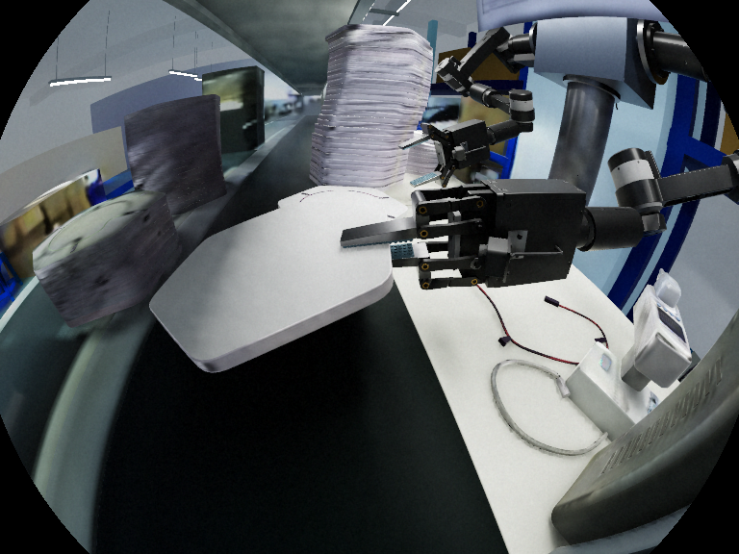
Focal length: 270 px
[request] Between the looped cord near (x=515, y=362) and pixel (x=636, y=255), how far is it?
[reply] I'd say 1173 mm.
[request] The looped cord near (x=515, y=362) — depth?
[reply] Maybe 241 mm.
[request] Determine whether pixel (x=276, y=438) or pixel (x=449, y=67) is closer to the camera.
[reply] It looks like pixel (x=276, y=438) is nearer.
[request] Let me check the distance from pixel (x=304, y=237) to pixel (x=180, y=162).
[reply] I get 457 mm.
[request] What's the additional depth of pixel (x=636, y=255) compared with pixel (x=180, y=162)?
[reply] Roughly 322 mm.
